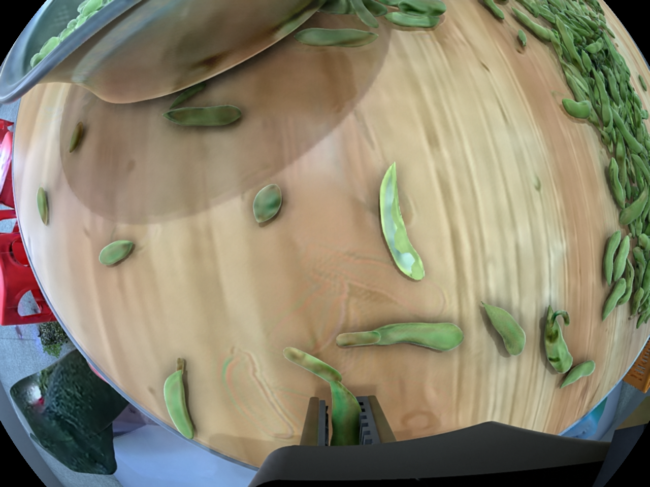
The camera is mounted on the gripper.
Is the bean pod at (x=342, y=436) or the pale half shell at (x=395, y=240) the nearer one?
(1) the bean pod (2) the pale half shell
(1)
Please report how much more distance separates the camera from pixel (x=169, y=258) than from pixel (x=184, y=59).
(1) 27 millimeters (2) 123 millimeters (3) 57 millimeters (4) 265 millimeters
(1)
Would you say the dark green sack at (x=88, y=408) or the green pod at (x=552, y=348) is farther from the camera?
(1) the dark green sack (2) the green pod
(1)
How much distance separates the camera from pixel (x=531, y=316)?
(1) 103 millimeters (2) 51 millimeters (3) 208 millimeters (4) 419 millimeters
(1)
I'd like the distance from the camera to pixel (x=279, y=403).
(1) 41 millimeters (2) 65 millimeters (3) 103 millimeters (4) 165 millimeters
(3)
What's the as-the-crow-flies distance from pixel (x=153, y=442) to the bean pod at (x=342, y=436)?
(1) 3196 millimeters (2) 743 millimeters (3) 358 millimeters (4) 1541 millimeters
(4)
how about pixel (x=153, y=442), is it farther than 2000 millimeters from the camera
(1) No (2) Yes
(1)
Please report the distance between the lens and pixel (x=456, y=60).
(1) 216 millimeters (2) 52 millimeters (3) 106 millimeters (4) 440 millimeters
(3)
